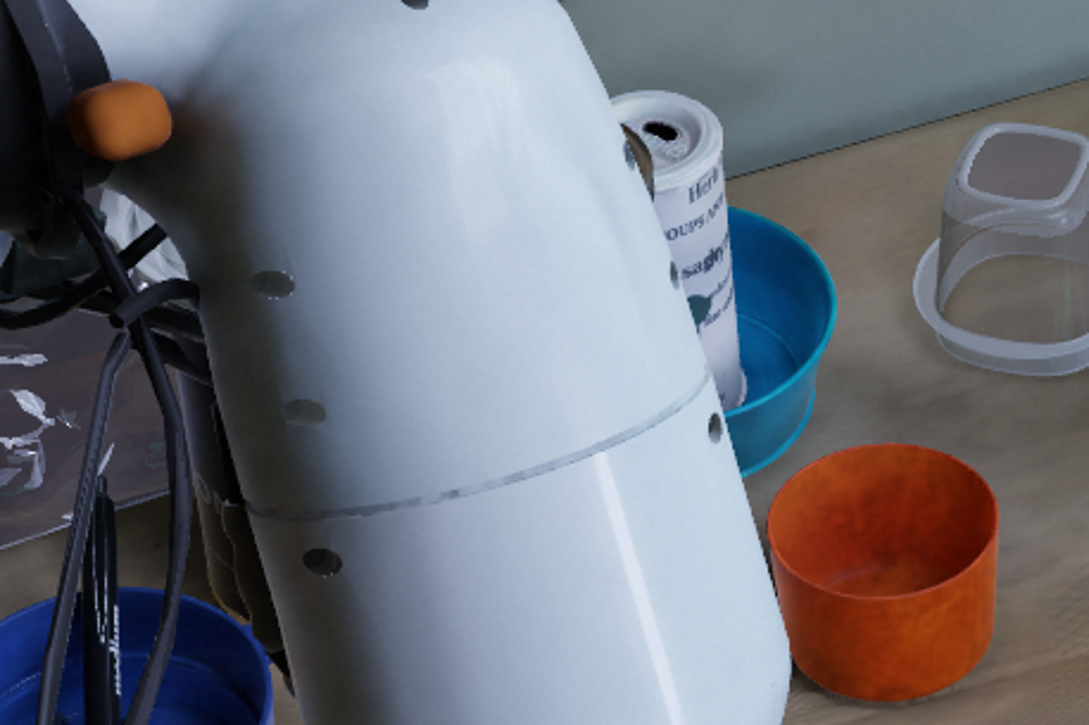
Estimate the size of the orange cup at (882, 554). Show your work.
Real size ~ 8.4 cm
Endpoints: (882, 445), (882, 701)
Size in the image = 701 - 445 = 256 px
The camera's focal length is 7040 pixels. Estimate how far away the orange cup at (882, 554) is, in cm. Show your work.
Depth = focal length * real size / size in the image = 7040 * 8.4 / 256 = 231.0 cm
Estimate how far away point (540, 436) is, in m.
1.512
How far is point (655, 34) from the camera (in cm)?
238.0
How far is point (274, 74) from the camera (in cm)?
151.4
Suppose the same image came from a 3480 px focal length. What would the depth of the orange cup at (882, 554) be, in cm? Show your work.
Depth = focal length * real size / size in the image = 3480 * 8.4 / 256 = 114.2 cm
